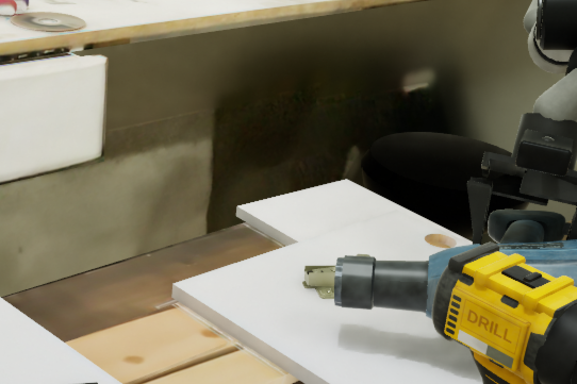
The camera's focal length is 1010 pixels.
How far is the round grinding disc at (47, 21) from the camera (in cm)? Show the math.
True size ~ 8.3 cm
Opposite edges: (10, 21), (84, 21)
Size in the image = 84 - 10 = 74 px
Distance from the camera = focal length * true size / size in the image = 1010 * 8.3 / 74 = 113.3 cm
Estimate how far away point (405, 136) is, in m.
2.115
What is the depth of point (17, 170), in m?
1.088
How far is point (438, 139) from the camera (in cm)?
209.0
